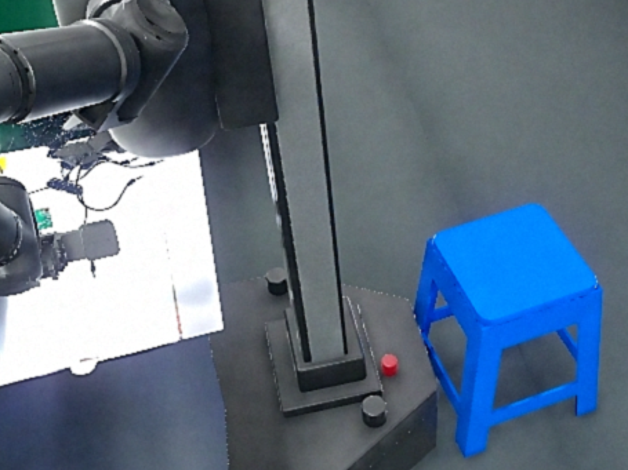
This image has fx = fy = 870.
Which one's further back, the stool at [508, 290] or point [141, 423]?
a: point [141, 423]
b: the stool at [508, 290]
b
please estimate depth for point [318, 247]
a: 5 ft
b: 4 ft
a
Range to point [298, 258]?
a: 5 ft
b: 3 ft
a
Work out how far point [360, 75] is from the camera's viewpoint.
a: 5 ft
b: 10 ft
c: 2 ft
b
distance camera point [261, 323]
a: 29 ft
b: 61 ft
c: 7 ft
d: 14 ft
c
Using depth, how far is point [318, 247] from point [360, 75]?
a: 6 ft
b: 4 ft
a
